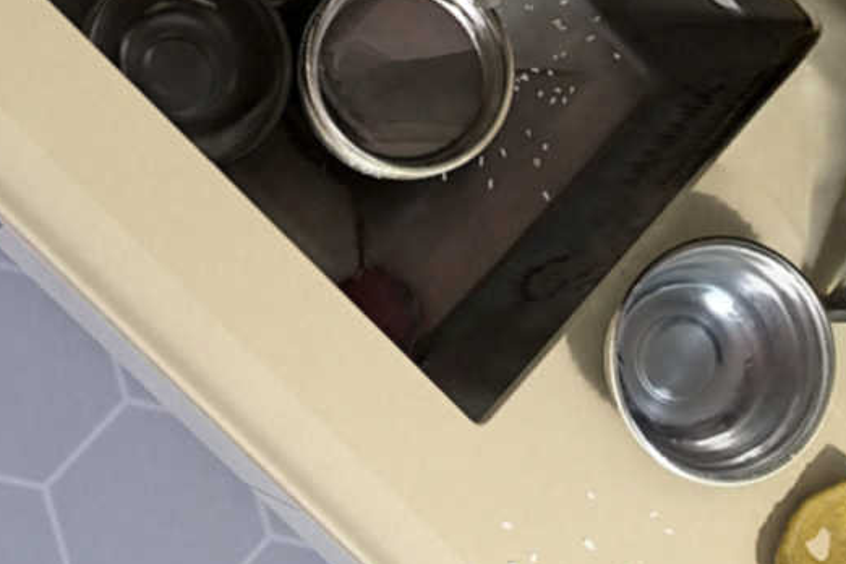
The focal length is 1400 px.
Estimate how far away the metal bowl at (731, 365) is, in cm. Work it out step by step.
Real span: about 14.5 cm
Opposite edges: (638, 276), (807, 445)
Span in the image = sqrt((807 - 638)^2 + (445 - 276)^2) = 239 px
Distance = focal length * real span / span in the image = 1400 * 14.5 / 239 = 84.9 cm
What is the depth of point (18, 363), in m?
1.579
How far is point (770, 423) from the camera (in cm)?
85.1
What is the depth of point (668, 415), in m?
0.868
